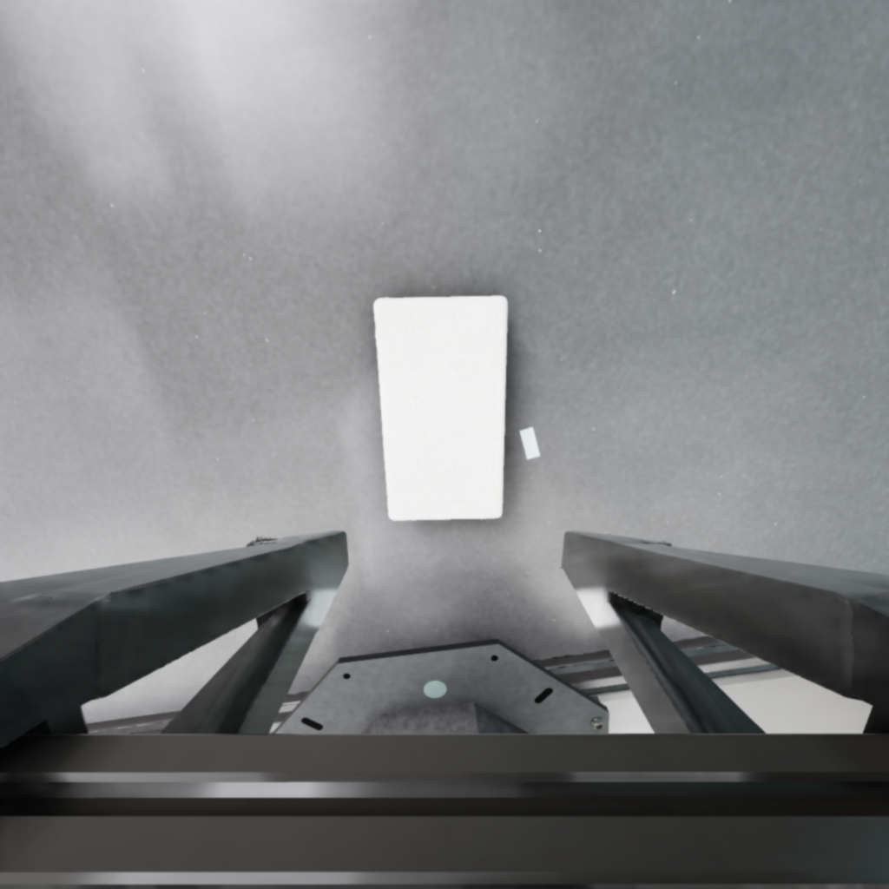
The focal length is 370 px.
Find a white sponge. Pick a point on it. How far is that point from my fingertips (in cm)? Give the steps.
Where the fingertips would meet: at (455, 539), depth ≈ 11.3 cm
White sponge: at (442, 480), depth ≈ 18.1 cm
Ahead = object depth - fingertip depth = 18.1 - 11.3 = 6.8 cm
Right of the fingertips ≈ -0.4 cm
Down from the fingertips ≈ -1.1 cm
Distance = sqrt(ahead^2 + right^2 + down^2) = sqrt(6.8^2 + (-0.4)^2 + (-1.1)^2) = 6.9 cm
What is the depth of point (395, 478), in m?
0.180
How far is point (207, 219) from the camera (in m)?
0.176
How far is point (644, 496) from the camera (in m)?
0.219
